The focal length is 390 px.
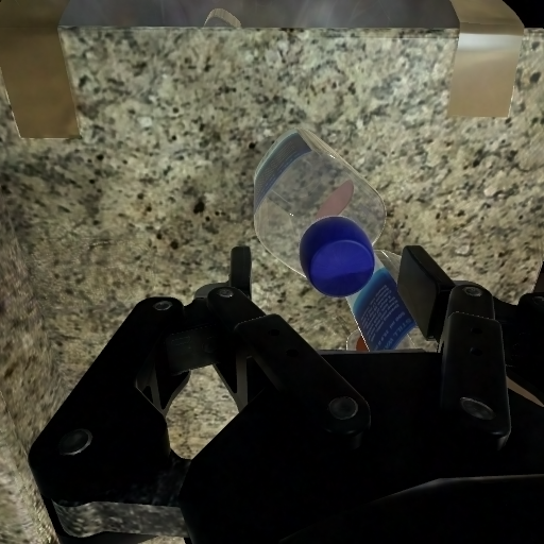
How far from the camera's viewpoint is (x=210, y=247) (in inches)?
13.73

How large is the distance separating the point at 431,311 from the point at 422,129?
0.748 feet

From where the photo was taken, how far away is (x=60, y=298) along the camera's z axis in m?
0.364

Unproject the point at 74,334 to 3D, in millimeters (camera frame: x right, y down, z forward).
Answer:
(-192, 61, 383)

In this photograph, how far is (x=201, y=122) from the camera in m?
0.302

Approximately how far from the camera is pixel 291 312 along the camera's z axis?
1.259 ft

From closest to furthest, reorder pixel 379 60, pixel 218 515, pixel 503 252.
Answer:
pixel 218 515
pixel 379 60
pixel 503 252

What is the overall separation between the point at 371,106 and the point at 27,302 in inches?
13.22

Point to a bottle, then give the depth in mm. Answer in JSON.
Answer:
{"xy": [300, 188], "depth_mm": 185}

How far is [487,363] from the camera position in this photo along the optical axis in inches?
3.36

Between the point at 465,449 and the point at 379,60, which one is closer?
the point at 465,449

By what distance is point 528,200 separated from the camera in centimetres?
34.3

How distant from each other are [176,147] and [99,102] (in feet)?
0.207

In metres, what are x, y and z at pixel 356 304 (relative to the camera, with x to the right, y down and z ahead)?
(0.070, 0.027, 0.327)

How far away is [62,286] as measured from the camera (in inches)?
14.14

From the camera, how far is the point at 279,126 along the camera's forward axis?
306 millimetres

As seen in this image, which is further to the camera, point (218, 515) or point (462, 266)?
point (462, 266)

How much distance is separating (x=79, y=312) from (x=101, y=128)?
17.4 cm
